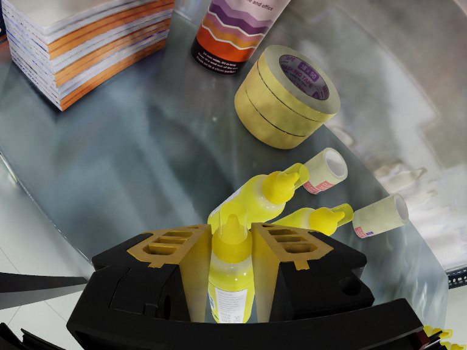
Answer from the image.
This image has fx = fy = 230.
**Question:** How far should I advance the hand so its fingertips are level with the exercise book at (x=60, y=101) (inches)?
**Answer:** 3.9 in

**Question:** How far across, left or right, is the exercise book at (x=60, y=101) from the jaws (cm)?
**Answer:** left 18.1 cm

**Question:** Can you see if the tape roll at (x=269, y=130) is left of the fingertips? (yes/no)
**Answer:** no

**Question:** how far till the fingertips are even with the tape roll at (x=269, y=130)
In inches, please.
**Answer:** 7.0 in

